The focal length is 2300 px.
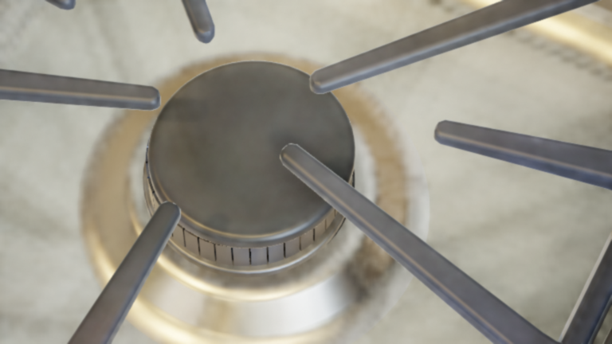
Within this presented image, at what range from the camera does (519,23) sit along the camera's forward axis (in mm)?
729

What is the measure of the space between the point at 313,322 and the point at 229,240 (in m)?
0.045

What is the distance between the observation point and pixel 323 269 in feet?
2.474

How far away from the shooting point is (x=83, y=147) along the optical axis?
2.592ft

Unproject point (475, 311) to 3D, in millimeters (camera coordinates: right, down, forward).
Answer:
(50, 41, 681)

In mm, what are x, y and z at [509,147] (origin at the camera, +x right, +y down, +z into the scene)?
(62, -7, 706)

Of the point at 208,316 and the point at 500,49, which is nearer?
the point at 208,316

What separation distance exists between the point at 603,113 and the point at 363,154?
0.288 ft

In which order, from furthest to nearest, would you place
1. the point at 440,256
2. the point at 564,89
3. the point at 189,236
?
the point at 564,89 > the point at 189,236 > the point at 440,256

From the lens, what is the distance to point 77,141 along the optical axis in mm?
791

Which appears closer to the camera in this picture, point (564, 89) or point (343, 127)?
point (343, 127)

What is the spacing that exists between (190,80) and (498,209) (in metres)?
0.114

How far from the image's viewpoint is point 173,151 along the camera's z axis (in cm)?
74.4

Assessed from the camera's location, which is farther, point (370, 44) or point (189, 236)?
point (370, 44)

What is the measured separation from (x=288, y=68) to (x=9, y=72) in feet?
0.313

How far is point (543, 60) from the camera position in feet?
2.642

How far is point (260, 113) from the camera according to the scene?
750 mm

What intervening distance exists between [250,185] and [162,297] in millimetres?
51

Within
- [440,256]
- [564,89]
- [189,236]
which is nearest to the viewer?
[440,256]

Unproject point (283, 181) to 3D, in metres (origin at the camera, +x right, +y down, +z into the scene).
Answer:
(-0.007, 0.003, 0.739)

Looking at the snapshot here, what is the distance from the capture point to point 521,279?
76.8 cm

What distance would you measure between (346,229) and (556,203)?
0.075 meters

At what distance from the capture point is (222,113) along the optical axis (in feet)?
2.461
